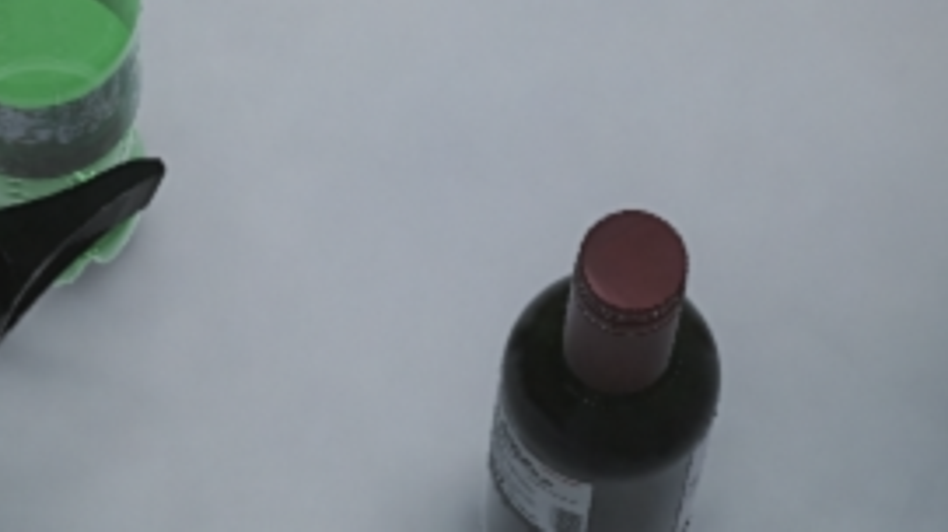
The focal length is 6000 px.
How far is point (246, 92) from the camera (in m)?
1.84
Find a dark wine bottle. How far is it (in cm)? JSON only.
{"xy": [624, 432], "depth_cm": 163.5}
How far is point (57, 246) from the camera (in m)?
1.66
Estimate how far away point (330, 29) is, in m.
1.85
